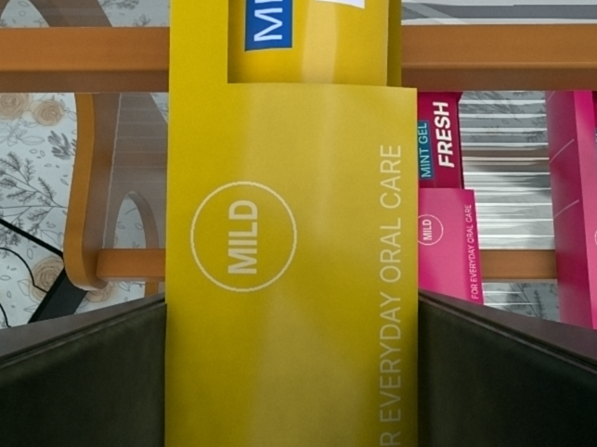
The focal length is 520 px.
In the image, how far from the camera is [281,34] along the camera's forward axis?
79 millimetres

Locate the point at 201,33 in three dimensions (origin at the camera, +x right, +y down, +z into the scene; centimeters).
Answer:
(-1.3, -2.6, 7.3)

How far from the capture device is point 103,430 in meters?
0.052

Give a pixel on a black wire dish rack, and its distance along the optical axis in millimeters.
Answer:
[69, 301], 402 millimeters

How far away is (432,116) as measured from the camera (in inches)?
10.87

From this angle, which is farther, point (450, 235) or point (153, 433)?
point (450, 235)

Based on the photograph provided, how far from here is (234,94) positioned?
0.235ft

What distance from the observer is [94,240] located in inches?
11.05

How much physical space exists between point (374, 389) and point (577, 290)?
0.711 feet

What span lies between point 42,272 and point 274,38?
43.2 centimetres

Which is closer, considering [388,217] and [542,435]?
[542,435]

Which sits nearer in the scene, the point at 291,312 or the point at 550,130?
the point at 291,312

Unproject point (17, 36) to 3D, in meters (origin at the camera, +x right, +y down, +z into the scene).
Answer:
(-0.089, -0.059, 0.168)

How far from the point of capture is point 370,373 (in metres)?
0.070

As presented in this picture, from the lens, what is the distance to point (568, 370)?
1.40 inches

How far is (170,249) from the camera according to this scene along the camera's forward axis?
71 mm

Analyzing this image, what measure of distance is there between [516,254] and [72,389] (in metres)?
0.270
